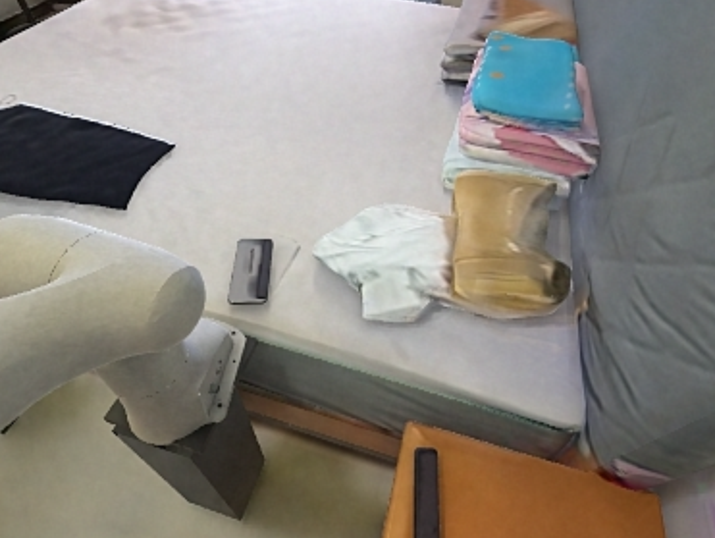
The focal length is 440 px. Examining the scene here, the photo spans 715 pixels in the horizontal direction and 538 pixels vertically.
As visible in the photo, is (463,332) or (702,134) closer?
(702,134)

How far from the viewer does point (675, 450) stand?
0.581 meters

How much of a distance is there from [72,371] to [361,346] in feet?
1.659

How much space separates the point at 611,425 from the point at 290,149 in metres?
0.958

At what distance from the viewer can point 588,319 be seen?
0.831m

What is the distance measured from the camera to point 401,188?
1113mm

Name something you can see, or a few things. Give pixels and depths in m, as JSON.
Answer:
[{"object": "white crumpled cloth", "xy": [392, 269], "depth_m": 0.865}, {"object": "dark pants", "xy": [47, 151], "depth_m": 1.130}, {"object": "tan package", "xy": [486, 209], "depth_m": 0.952}, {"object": "black phone", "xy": [245, 269], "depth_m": 0.915}]

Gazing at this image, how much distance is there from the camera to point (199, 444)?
0.708 metres

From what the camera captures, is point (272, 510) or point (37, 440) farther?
point (37, 440)

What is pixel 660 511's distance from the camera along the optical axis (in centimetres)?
70.7

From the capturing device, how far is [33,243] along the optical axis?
448 millimetres

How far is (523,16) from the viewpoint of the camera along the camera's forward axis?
1464 mm

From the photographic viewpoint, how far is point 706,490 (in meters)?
0.647

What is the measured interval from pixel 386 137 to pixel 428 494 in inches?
35.96

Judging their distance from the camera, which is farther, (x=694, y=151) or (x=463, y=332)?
(x=463, y=332)

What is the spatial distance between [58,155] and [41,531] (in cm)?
90.5

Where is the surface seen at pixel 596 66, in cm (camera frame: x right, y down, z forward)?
(66.8, -57.4, 115.8)

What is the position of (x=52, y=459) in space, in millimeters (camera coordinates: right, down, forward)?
(-775, 472, 1181)
